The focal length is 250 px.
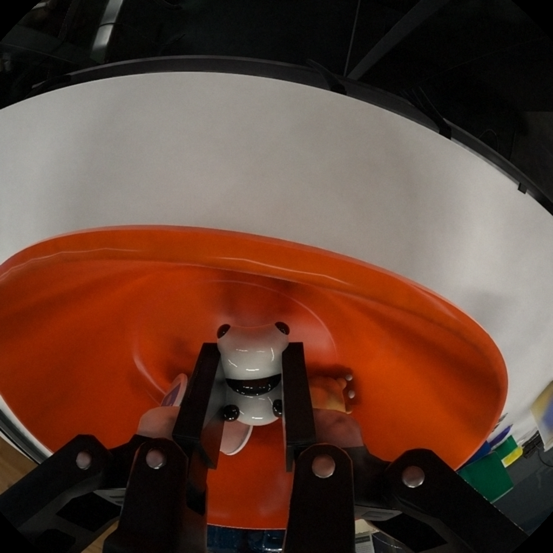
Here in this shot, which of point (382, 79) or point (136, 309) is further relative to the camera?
point (382, 79)

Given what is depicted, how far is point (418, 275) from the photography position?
0.316 ft

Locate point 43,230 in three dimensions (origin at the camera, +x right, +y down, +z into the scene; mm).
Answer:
(-115, -23, 84)

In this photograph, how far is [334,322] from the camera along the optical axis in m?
0.100

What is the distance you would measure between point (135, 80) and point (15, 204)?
95 mm

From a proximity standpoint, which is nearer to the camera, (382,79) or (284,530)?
(284,530)

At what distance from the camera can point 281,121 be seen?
71 millimetres

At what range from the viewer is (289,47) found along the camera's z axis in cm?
58.5

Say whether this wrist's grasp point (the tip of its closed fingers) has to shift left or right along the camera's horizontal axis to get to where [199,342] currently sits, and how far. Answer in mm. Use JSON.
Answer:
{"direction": "left", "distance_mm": 27}

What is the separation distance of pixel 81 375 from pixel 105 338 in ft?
0.070

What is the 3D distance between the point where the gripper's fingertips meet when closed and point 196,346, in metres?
0.037

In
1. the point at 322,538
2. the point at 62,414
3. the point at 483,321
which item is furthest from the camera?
the point at 483,321

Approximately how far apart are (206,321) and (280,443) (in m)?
0.095

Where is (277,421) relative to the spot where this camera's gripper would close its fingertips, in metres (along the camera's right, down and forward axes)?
(0.009, 0.058, 0.050)

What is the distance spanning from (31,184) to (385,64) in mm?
440

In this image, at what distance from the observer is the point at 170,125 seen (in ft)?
0.231

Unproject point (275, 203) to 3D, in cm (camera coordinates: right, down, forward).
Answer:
(0.0, -2.5, 8.4)

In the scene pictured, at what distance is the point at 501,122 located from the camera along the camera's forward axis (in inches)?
24.86

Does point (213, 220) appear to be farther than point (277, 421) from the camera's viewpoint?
No

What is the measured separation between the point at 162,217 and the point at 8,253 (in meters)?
0.120

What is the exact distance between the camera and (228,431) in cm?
10.2

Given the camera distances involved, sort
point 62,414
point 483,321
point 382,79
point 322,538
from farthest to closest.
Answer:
point 382,79
point 483,321
point 62,414
point 322,538

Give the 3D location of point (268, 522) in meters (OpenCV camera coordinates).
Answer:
(-0.005, 0.147, 0.098)

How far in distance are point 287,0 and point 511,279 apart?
1047 millimetres

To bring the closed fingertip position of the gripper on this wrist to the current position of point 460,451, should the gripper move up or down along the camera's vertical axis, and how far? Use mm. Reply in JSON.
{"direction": "down", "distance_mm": 32}

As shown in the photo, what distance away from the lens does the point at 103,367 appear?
3.70 inches

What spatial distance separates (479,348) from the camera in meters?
0.026
